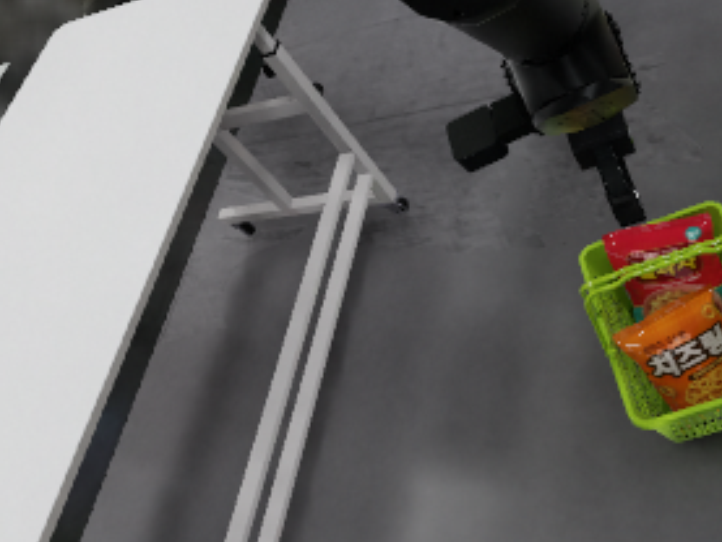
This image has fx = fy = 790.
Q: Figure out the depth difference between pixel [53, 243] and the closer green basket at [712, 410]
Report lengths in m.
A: 0.2 meters
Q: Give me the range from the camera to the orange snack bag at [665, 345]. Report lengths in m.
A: 1.2 meters
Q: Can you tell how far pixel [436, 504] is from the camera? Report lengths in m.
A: 1.5 meters
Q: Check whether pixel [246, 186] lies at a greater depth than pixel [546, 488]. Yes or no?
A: yes
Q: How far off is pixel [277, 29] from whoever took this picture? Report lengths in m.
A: 2.6 meters
